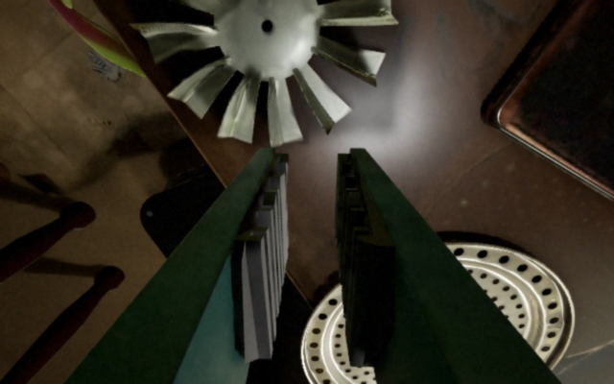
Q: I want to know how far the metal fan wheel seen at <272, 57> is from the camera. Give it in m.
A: 0.116m
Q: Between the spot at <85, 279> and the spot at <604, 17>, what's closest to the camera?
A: the spot at <604, 17>
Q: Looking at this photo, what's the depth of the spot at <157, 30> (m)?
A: 0.109m
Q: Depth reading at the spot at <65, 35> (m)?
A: 0.778m
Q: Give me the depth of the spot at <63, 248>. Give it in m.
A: 1.080m
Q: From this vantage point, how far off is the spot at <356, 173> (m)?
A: 0.060m
